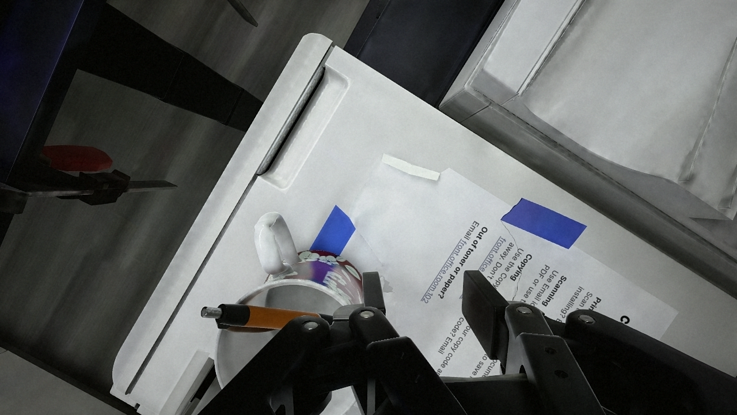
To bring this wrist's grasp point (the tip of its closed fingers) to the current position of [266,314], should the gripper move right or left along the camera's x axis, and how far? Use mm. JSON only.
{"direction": "left", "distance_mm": 83}

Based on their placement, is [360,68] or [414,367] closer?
[414,367]

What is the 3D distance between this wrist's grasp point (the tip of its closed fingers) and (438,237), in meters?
0.135

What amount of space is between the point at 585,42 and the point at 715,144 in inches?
4.17

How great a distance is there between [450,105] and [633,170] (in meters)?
0.149

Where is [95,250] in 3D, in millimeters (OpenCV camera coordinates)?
(-966, 152, 1287)

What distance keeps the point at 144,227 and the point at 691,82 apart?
1.457 m

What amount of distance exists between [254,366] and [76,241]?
155.7 centimetres

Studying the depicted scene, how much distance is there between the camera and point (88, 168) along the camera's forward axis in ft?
1.162

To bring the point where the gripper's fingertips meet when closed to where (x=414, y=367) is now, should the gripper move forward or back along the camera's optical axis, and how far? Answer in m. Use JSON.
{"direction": "back", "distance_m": 0.083}

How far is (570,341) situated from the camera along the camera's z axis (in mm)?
117

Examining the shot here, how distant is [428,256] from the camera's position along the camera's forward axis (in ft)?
0.989

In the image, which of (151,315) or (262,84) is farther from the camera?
(262,84)

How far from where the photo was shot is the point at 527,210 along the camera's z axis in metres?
0.299

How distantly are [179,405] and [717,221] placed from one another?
451 millimetres

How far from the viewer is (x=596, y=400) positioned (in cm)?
7.7

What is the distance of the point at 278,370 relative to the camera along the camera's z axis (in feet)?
0.304

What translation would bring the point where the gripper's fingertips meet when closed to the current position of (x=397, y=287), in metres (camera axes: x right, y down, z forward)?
(0.000, 0.029, 0.133)

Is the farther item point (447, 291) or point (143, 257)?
point (143, 257)

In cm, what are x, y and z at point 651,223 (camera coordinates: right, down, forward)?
(24.1, 1.4, 30.9)

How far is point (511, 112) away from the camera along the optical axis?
0.897ft

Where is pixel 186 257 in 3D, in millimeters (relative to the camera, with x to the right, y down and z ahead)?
(-152, 42, 303)

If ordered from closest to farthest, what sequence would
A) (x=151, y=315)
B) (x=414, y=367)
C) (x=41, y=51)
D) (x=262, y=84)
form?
(x=414, y=367)
(x=41, y=51)
(x=151, y=315)
(x=262, y=84)

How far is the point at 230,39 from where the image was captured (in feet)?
4.065

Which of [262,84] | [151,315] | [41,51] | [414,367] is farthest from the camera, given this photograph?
[262,84]

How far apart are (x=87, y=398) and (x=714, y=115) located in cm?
168.8

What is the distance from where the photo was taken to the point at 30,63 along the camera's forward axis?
0.779 ft
